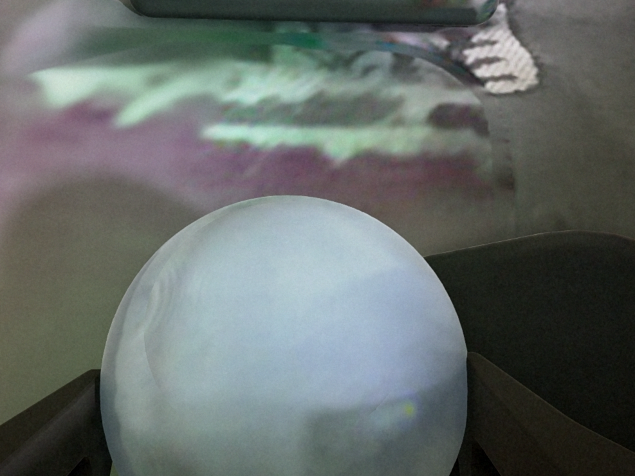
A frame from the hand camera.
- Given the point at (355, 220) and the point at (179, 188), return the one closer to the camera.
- The point at (355, 220)
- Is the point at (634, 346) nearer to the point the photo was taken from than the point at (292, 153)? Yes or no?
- Yes
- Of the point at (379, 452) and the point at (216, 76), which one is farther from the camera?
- The point at (216, 76)
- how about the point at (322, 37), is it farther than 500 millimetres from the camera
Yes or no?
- No
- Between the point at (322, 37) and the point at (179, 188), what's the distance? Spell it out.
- Seventy-seven millimetres
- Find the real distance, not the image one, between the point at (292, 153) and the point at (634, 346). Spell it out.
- One hundred thirteen millimetres
